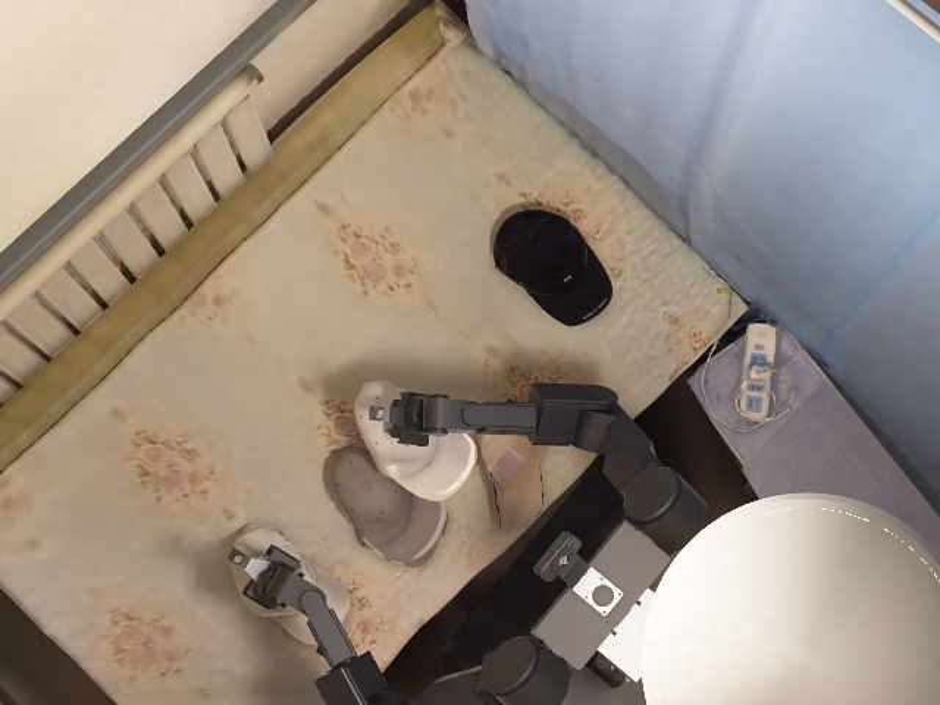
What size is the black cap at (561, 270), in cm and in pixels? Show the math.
Actual size ≈ 28.1 cm
Opposite edges: (504, 220), (605, 308)
Size in the image = √((605 − 504)² + (308 − 220)²) = 134 px
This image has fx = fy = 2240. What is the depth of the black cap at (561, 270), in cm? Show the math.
Distance from the camera = focal length × actual size / size in the image = 2240 × 28.1 / 134 = 469.7 cm
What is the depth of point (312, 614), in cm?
421.9
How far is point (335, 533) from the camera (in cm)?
466.9
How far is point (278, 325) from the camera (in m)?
4.744
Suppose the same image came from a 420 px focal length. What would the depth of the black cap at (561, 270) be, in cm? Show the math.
Distance from the camera = focal length × actual size / size in the image = 420 × 28.1 / 134 = 88.1 cm
